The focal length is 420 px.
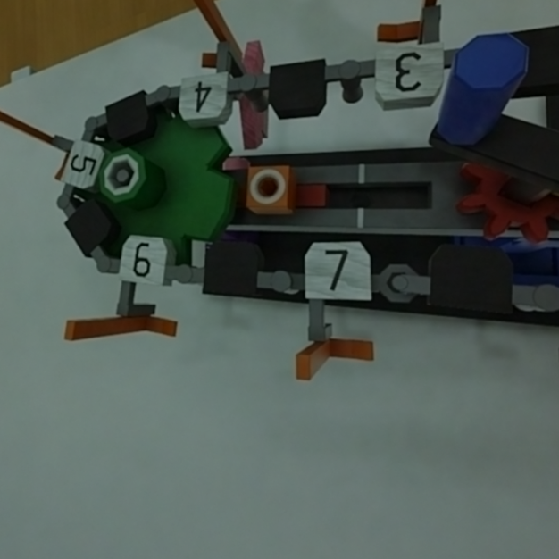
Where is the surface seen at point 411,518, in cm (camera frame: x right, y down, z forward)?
(7.3, 14.7, 31.1)

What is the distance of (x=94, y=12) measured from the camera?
1219 mm

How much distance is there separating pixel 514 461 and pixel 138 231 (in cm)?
26.4

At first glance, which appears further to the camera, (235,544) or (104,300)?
(104,300)

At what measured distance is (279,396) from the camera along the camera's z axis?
0.328 meters

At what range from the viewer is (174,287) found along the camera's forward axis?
0.346m

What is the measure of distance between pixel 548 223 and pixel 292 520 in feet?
0.844

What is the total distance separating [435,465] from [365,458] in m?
0.041

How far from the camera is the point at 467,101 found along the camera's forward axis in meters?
0.106

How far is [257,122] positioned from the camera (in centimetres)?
23.7

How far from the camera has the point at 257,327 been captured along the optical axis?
1.088 feet

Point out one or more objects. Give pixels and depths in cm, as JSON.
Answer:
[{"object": "crank", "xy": [477, 127], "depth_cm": 12.1}, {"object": "pinion", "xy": [478, 174], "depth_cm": 17.0}, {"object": "chain", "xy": [468, 286], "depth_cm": 14.8}, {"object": "sliding bracket", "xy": [264, 185], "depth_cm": 18.3}]

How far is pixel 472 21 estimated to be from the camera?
30.7 centimetres

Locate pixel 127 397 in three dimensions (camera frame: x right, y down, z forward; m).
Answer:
(-0.138, 0.098, 0.352)

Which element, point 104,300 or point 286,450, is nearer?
point 286,450

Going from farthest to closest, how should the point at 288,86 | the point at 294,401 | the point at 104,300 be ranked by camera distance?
1. the point at 104,300
2. the point at 294,401
3. the point at 288,86

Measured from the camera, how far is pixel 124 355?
353 millimetres

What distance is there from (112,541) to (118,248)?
28.9cm
